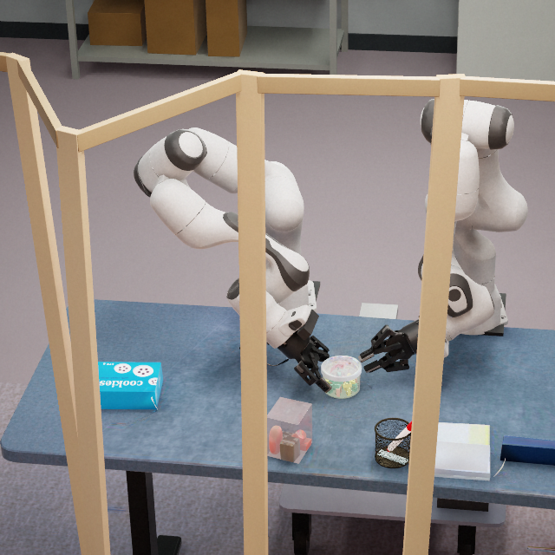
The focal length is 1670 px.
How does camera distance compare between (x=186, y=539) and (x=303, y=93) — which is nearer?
(x=303, y=93)

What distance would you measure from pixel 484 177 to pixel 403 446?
0.695 metres

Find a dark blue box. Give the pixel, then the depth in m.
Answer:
(534, 455), 3.791 m

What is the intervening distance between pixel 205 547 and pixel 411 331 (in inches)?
43.34

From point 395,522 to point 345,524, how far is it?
14.6 cm

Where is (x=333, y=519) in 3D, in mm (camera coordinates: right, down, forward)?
(163, 702, 4852)

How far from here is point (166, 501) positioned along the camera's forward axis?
4940 millimetres

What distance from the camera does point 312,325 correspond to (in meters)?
4.007

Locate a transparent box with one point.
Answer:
(288,440)

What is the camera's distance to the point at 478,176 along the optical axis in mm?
3868

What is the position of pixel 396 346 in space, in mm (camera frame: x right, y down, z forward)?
(288, 167, 4034)

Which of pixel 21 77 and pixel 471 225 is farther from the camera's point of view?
pixel 471 225

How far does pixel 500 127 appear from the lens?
384.6cm

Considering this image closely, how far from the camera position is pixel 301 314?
3990 millimetres

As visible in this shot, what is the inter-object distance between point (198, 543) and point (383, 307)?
35.04 inches

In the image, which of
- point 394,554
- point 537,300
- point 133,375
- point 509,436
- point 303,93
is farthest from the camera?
point 537,300

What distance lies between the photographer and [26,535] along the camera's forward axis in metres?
4.816

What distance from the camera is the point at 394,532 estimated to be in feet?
15.727

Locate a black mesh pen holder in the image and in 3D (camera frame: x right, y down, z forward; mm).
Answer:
[395, 465], at (268, 429, 3811)

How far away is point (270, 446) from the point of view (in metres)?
3.836
